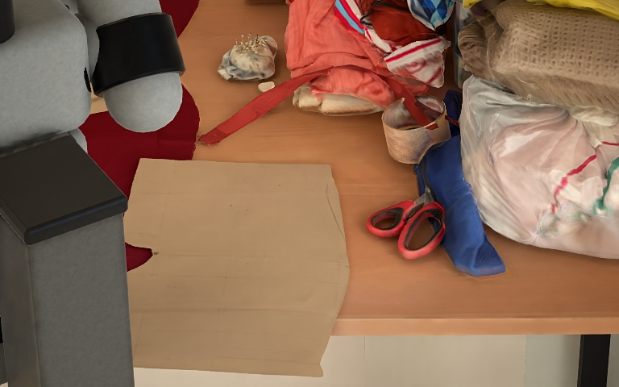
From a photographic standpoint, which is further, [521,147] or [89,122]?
[89,122]

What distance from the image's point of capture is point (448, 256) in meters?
2.877

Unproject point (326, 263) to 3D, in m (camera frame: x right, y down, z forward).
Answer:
(0.020, 0.082, 2.864)

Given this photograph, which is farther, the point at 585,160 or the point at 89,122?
the point at 89,122

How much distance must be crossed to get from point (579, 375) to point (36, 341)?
1.539m

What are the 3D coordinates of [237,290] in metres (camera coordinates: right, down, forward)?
(-0.083, 0.112, 2.820)

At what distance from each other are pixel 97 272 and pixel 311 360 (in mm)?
423

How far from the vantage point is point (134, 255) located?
2882 mm

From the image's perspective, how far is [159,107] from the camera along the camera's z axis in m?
2.434

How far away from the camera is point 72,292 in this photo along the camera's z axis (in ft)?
7.768

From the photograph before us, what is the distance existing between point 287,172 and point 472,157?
24.3 cm

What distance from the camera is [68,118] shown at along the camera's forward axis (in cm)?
243.9

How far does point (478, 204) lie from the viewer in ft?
9.514

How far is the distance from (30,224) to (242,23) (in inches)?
40.93

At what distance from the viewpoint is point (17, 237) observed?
91.78 inches

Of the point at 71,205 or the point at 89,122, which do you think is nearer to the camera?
the point at 71,205

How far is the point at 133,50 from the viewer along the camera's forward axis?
2421mm
